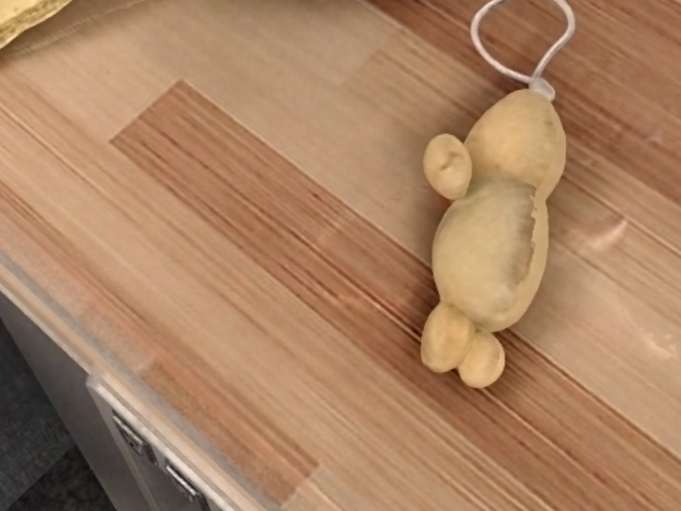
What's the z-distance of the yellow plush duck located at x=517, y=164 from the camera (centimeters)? 36 cm
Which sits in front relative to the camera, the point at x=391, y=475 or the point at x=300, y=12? The point at x=391, y=475
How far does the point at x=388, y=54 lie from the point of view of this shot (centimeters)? 42 cm
